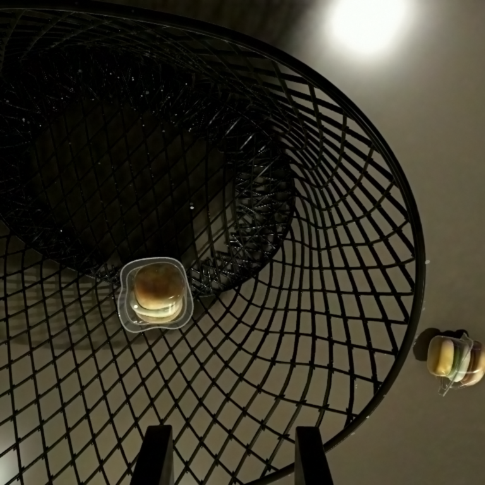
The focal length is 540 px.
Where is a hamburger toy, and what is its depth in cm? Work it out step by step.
Location: (171, 302)
Edge pixels: (118, 298), (190, 290)
Apparent size = sqrt((190 - 118)^2 + (298 - 290)^2) = 72 px
Actual size ≈ 3.6 cm
Depth = focal length * actual size / apparent size = 540 * 3.6 / 72 = 27.0 cm
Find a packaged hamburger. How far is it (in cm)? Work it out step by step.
Location: (453, 364)
Edge pixels: (454, 337), (459, 388)
Apparent size = sqrt((459 - 454)^2 + (388 - 337)^2) = 51 px
Actual size ≈ 2.8 cm
Depth = focal length * actual size / apparent size = 540 * 2.8 / 51 = 29.6 cm
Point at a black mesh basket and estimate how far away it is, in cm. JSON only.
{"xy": [74, 36], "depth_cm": 17.7}
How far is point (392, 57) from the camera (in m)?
0.24
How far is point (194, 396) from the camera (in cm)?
32.1
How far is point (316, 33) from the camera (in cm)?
23.5
